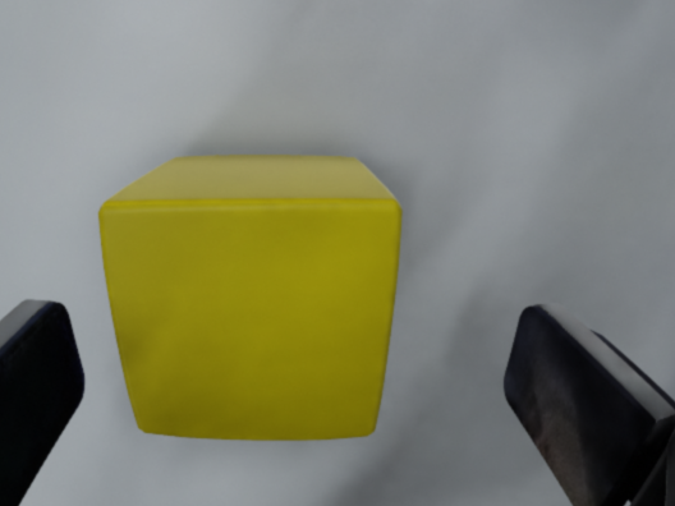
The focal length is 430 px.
| the yellow cube at (234, 280) vs point (400, 19) nearer | the yellow cube at (234, 280) |
| point (655, 44) to point (294, 197) depth separation | 1.8 inches |
| line length point (248, 77) to the yellow cube at (234, 280) | 2.4 inches |
| point (194, 280)/point (68, 148) closer to camera | point (194, 280) |
| point (248, 77) camera distance | 4.0 inches |
| distance between point (68, 148) and point (65, 64) | 0.9 inches |
